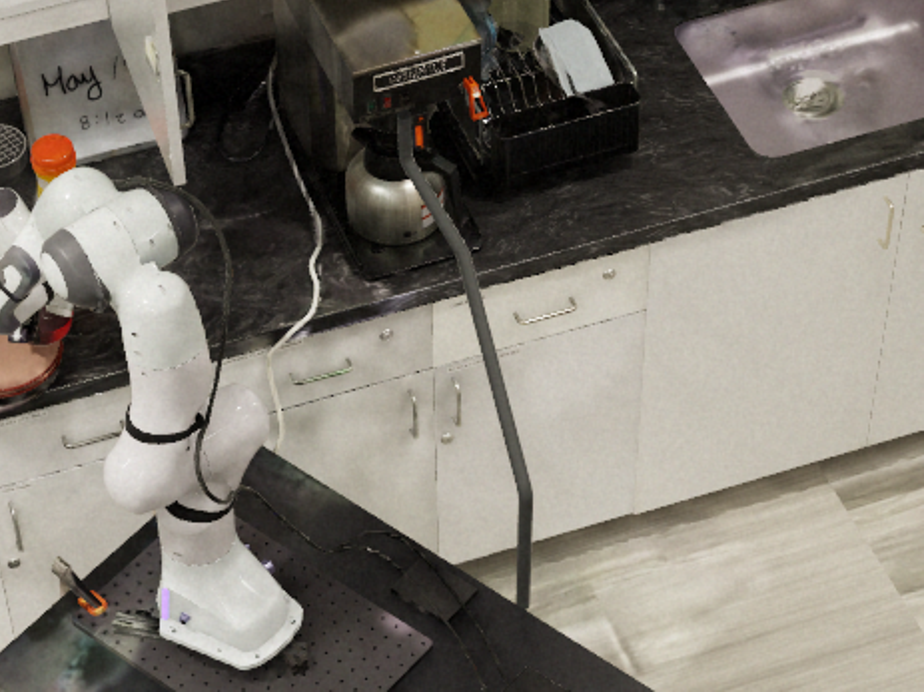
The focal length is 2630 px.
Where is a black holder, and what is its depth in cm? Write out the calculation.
Location: (545, 144)
Edge pixels: (491, 154), (640, 113)
Apparent size = sqrt((640 - 491)**2 + (154 - 113)**2) = 155 px
Actual size ~ 26.0 cm
Distance = focal length * actual size / apparent size = 2630 * 26.0 / 155 = 441.2 cm
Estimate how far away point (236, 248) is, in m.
4.423
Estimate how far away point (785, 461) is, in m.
4.993
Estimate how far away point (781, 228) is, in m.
4.520
